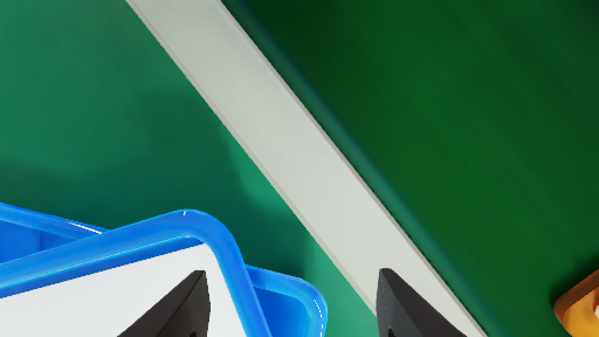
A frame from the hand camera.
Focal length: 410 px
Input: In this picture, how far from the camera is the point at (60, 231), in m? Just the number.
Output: 0.213
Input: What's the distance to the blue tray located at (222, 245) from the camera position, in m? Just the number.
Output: 0.164
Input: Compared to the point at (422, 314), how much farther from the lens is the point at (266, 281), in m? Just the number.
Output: 0.111
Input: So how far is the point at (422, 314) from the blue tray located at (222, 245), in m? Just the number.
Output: 0.101
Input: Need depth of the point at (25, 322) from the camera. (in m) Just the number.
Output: 0.227
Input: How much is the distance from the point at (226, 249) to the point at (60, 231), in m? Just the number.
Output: 0.107
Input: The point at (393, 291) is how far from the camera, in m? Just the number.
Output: 0.090
